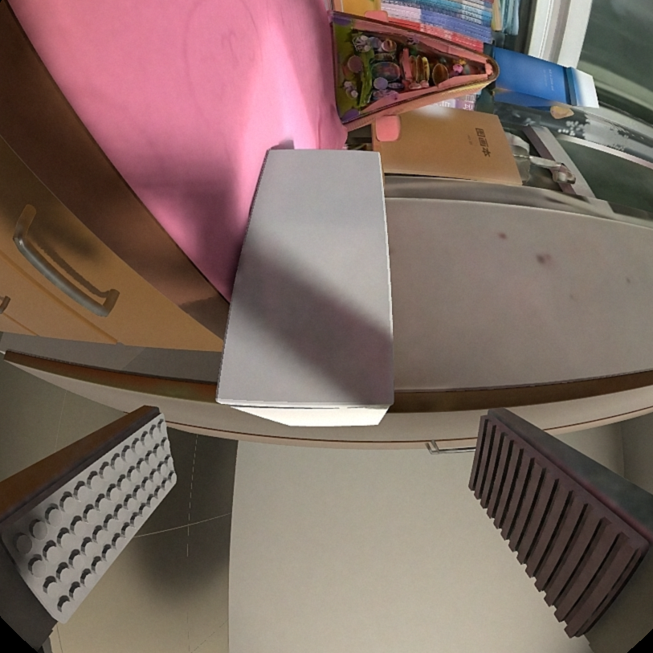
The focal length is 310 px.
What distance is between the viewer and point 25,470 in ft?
0.104

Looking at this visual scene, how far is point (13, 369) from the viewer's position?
0.459m

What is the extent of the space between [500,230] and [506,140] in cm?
21.7

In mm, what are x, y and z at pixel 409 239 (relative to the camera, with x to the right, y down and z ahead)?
(111, -115, 396)

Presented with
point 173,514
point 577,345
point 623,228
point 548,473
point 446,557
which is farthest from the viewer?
point 446,557

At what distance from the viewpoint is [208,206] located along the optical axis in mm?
80

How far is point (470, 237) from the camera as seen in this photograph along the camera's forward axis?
1.272 ft

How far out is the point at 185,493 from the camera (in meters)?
1.188

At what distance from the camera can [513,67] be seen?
1.250ft

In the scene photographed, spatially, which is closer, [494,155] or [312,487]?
[494,155]

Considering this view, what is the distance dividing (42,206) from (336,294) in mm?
180

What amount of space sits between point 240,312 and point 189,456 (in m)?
1.445

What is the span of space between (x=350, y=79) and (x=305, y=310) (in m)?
0.391

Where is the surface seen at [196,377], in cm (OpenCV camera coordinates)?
(-15.4, 6.1, 34.6)

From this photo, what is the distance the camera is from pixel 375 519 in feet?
5.097

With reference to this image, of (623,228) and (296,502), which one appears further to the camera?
(296,502)

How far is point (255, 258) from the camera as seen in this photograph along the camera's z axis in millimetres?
101
